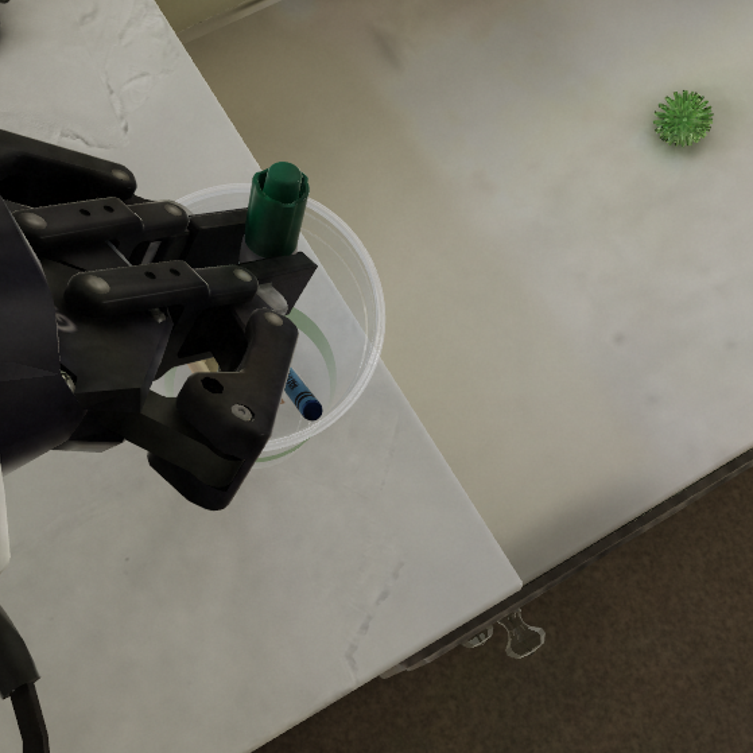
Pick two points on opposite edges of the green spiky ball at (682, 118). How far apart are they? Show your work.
Physical size: about 4.0 cm
Endpoints: (653, 113), (712, 123)
Apparent size = sqrt((712 - 653)^2 + (123 - 113)^2) = 60 px
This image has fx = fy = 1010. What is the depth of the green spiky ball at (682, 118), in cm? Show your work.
Depth = focal length * physical size / apparent size = 1010 * 4.0 / 60 = 67.3 cm
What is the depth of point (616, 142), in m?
0.730
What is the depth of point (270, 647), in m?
0.397
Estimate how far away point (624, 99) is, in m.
0.744
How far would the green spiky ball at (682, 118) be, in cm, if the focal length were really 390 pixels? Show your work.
Depth = focal length * physical size / apparent size = 390 * 4.0 / 60 = 26.0 cm
